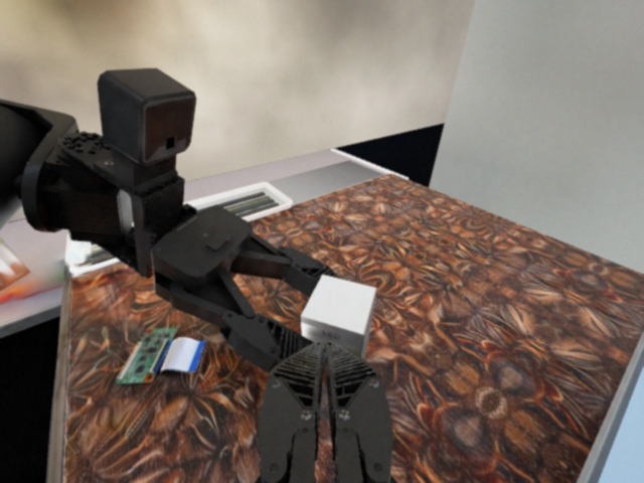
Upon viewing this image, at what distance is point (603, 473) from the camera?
0.120 m

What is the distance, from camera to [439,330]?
11.59 inches

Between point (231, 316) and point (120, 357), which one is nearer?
point (231, 316)

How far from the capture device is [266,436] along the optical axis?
10.5cm

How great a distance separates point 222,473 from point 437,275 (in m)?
0.311

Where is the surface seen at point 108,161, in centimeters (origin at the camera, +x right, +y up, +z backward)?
(-15.8, 5.9, -19.8)

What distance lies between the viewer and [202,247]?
0.708 ft

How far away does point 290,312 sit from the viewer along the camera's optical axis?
0.315m

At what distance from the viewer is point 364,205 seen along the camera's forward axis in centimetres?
52.7

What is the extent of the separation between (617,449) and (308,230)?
15.12 inches

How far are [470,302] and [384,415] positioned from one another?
26.2 cm

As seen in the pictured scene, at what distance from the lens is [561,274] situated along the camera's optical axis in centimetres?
36.7

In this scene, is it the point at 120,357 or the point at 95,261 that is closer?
the point at 120,357

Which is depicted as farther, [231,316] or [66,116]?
[66,116]

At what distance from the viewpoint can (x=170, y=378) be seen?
25.2 cm

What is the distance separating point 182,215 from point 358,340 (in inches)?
7.38

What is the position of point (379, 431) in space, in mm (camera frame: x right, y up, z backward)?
(23, -76, -107)

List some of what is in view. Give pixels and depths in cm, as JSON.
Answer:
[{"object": "green circuit board", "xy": [148, 357], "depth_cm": 26.5}, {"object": "white blue ribbon cable", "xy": [184, 351], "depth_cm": 26.4}, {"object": "white tray", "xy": [255, 188], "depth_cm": 58.2}]
